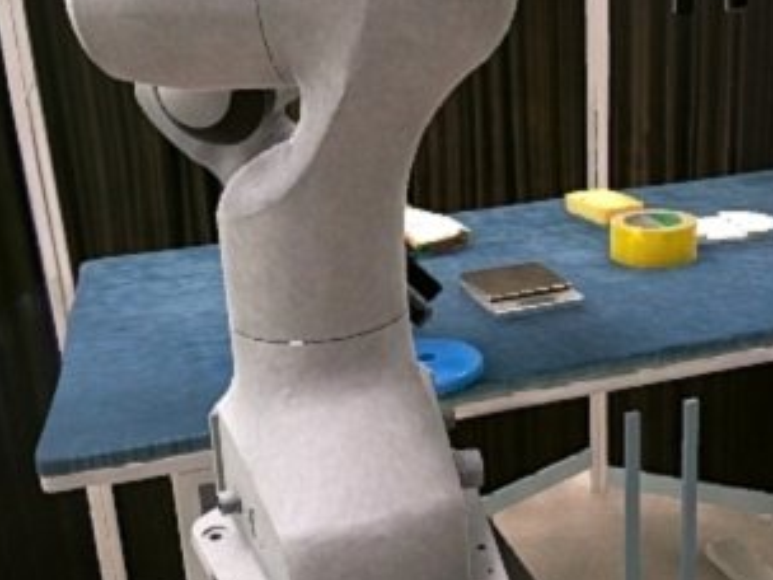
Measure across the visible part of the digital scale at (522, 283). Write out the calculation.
True size ≈ 10.9 cm
Opposite edges: (470, 297), (566, 281)
Apparent size = √((566 − 470)² + (297 − 281)²) = 97 px
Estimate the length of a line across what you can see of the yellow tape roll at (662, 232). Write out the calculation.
True size ≈ 10.4 cm
Opposite edges: (610, 237), (696, 237)
Apparent size = 696 − 610 = 86 px
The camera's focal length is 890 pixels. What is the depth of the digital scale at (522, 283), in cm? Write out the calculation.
Depth = focal length × true size ÷ apparent size = 890 × 10.9 ÷ 97 = 100.0 cm
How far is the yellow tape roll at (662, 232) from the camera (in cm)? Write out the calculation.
Depth = focal length × true size ÷ apparent size = 890 × 10.4 ÷ 86 = 107.6 cm
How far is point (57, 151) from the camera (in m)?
1.358
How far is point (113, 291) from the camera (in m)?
1.141
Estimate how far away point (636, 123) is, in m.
1.719
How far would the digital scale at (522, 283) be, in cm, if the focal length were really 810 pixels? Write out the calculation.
Depth = focal length × true size ÷ apparent size = 810 × 10.9 ÷ 97 = 91.0 cm
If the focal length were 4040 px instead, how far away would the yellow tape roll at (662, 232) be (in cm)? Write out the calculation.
Depth = focal length × true size ÷ apparent size = 4040 × 10.4 ÷ 86 = 488.6 cm
